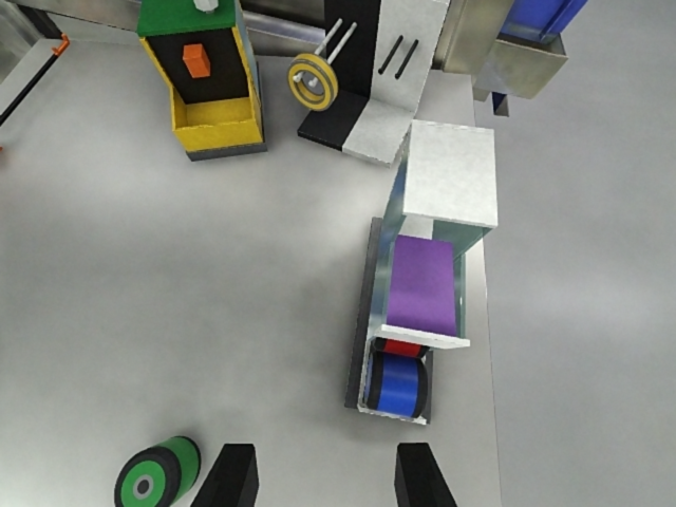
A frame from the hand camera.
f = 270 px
How far is the green cylinder near (180, 459) from me, looking through this camera?
A. 35 cm B. 18 cm C. 9 cm D. 68 cm
-> B
Compute the depth of the yellow box near (204, 118) in camera coordinates.
A. 29 cm B. 43 cm
-> A
Which one is less deep in the scene, the yellow ring near (310, 64) or the blue cylinder near (397, 375)?
A. the yellow ring B. the blue cylinder
-> B
